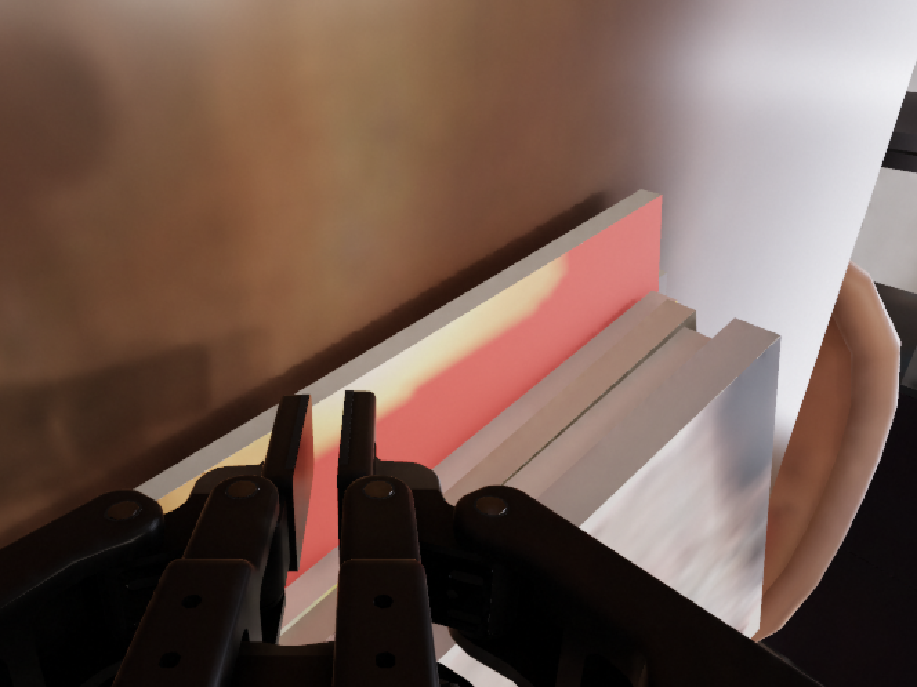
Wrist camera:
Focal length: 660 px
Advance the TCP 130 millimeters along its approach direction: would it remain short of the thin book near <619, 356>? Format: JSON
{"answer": false}
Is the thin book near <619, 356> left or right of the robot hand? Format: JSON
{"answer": "right"}
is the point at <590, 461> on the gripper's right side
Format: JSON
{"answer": true}
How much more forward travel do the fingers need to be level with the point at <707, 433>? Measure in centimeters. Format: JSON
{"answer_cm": 5.8}
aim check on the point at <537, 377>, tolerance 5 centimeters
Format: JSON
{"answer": false}
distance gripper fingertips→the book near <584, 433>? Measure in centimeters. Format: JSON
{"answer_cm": 10.7}
